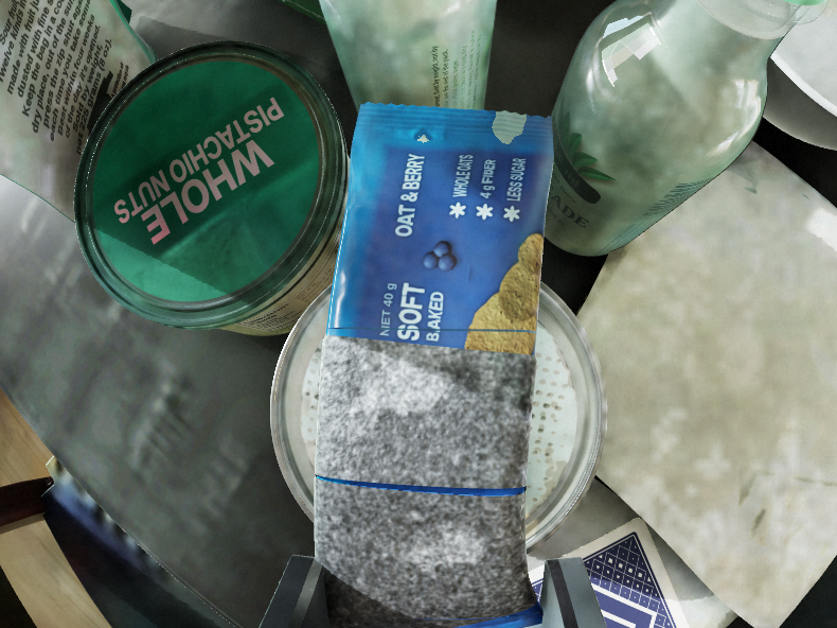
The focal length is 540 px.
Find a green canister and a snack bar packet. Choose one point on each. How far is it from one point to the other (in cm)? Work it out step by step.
Green canister: pixel (260, 194), depth ≈ 13.8 cm
Snack bar packet: pixel (481, 208), depth ≈ 11.1 cm
Offset across the image ≈ 5.8 cm
Depth offset = 13.8 - 11.1 = 2.7 cm
Straight-line distance = sqrt(offset across the image^2 + depth offset^2) = sqrt(5.8^2 + 2.7^2) = 6.4 cm
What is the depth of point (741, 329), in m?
0.181
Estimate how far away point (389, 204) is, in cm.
11.3
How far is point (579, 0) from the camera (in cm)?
22.5
